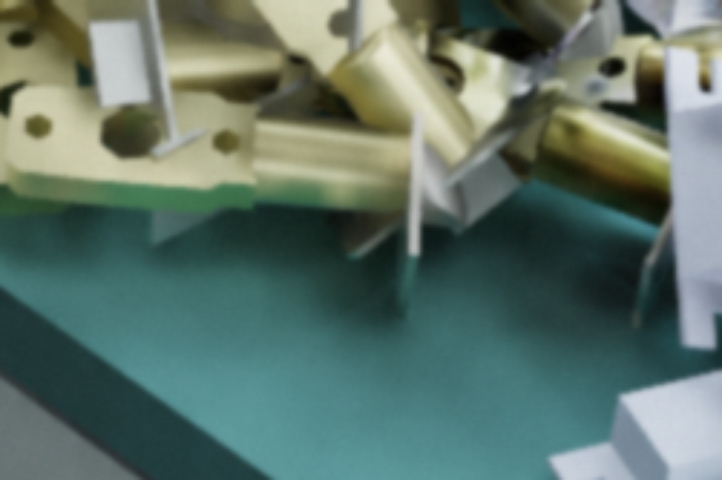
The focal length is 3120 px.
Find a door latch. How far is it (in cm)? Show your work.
Position in the image: (38, 162)
Edges: (23, 89), (443, 226)
Span in the image = sqrt((443 - 23)**2 + (226 - 89)**2) = 442 px
Real span ~ 9.4 cm
Distance = focal length * real span / span in the image = 3120 * 9.4 / 442 = 66.4 cm
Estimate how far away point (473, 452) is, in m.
0.641
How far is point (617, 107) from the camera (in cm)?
68.9
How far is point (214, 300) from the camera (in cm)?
67.2
